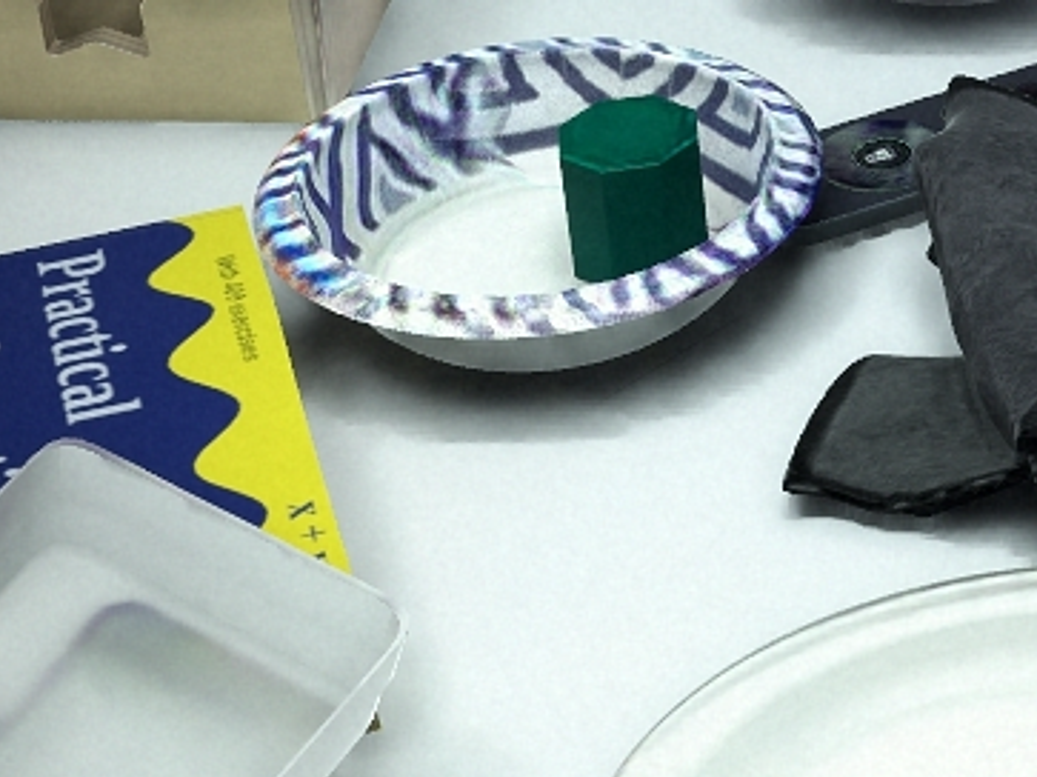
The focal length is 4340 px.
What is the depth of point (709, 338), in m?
1.155
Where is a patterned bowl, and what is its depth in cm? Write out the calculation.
Position in the image: (441, 187)
Opposite edges: (254, 204), (810, 204)
Span in pixels = 810 - 254 = 556 px
Physical span ≈ 15.0 cm
Distance = focal length × physical span / span in pixels = 4340 × 15.0 / 556 = 117.1 cm
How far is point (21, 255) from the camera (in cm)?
113.3
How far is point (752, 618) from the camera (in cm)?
105.6
